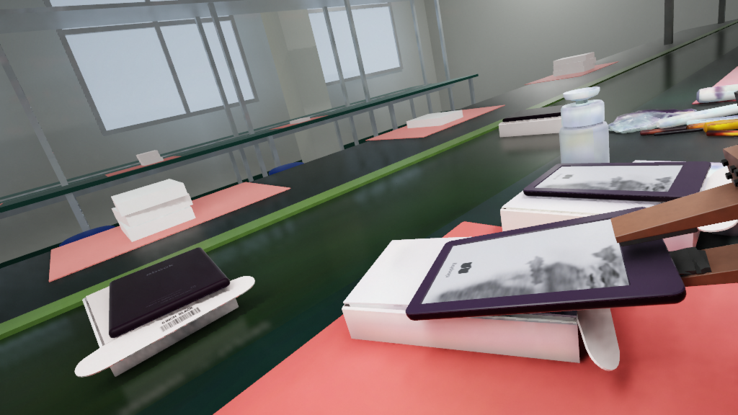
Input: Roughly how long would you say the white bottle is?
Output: Tip to tip, the white bottle measures about 101 millimeters.
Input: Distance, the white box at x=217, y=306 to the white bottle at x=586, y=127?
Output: Straight-line distance, the white box at x=217, y=306 to the white bottle at x=586, y=127: 491 millimeters.
